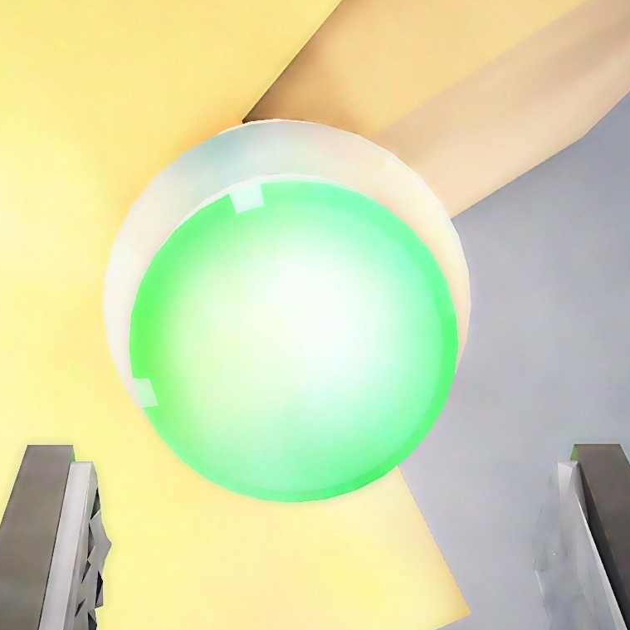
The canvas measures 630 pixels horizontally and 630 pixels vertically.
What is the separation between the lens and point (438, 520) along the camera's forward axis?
92.9 cm

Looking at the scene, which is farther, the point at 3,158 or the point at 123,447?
the point at 123,447

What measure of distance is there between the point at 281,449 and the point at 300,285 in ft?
0.09

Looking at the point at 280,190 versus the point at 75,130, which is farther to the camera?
the point at 75,130

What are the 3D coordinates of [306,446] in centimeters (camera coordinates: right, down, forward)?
(-0.1, 2.0, 15.9)

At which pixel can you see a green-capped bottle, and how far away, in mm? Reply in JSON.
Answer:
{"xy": [303, 380], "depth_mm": 156}

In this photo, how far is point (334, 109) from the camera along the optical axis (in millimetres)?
278

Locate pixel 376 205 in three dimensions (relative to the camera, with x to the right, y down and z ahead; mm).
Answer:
(9, -17, 155)

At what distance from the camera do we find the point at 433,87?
27.9 cm

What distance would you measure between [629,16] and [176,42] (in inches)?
6.77

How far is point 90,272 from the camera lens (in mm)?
274

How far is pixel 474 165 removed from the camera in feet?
1.76

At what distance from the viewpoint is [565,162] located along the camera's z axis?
0.86m

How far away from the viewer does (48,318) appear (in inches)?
10.88

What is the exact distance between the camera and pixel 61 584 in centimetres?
8.6

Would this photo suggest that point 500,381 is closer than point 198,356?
No

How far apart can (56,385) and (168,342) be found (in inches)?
5.39
